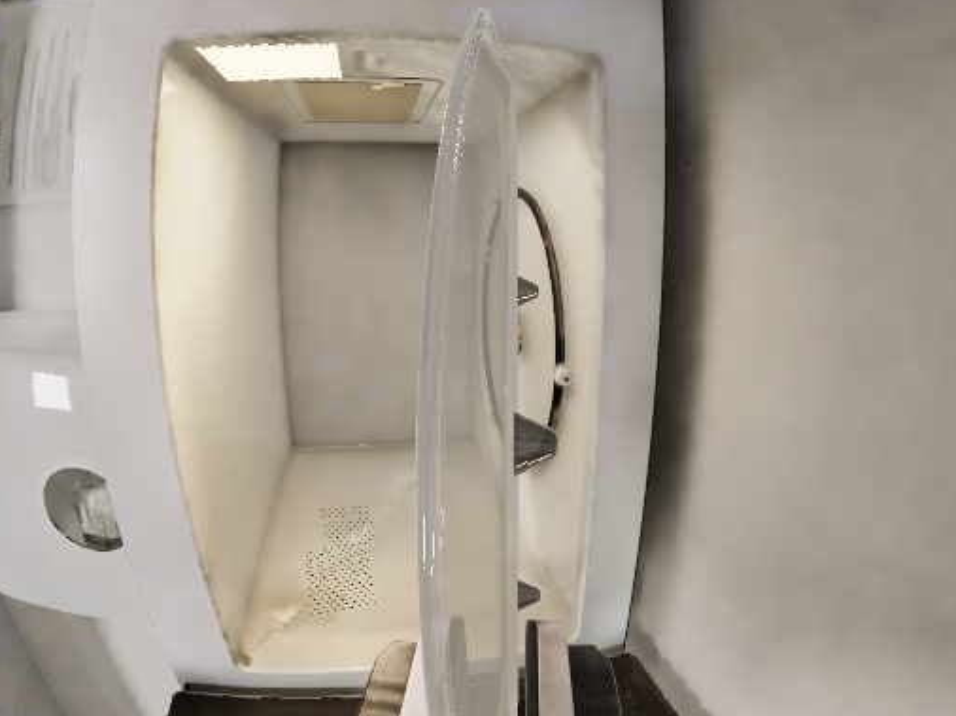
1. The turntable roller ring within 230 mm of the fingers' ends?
Yes.
